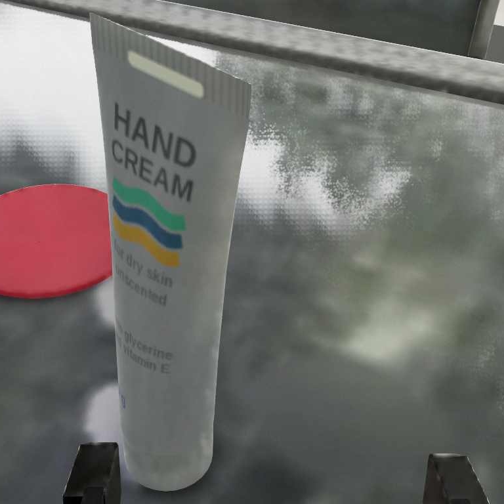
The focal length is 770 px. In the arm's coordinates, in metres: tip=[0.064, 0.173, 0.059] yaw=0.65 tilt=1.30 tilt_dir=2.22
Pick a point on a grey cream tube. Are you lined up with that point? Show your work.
Grey cream tube: at (179, 256)
Spot straight below the gripper: below the picture
Error right in the picture ≈ -0.025 m
Error up in the picture ≈ 0.055 m
Picture right, in the arm's axes = (cos(yaw), sin(yaw)) = (cos(0.65), sin(0.65)) = (0.796, 0.605)
Picture up, in the arm's axes = (-sin(yaw), cos(yaw)) = (-0.605, 0.796)
Move = error right · picture right + error up · picture up = -0.025 · (0.796, 0.605) + 0.055 · (-0.605, 0.796) = (-0.053, 0.029) m
Goal = tip + move = (0.064, 0.173) + (-0.053, 0.029) = (0.011, 0.202) m
Length of the move = √((-0.053)² + 0.029²) = 0.060 m
Lined up (within 0.02 m)? 0.060 ≥ 0.02, so no
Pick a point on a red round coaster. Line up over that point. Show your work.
Red round coaster: at (25, 256)
Spot straight below the gripper: below the picture
Error right in the picture ≈ -0.108 m
Error up in the picture ≈ 0.180 m
Picture right, in the arm's axes = (cos(yaw), sin(yaw)) = (cos(0.65), sin(0.65)) = (0.796, 0.605)
Picture up, in the arm's axes = (-sin(yaw), cos(yaw)) = (-0.605, 0.796)
Move = error right · picture right + error up · picture up = -0.108 · (0.796, 0.605) + 0.180 · (-0.605, 0.796) = (-0.195, 0.078) m
Goal = tip + move = (0.064, 0.173) + (-0.195, 0.078) = (-0.131, 0.251) m
Length of the move = √((-0.195)² + 0.078²) = 0.210 m
Lined up already (within 0.02 m)? 0.210 ≥ 0.02, so no
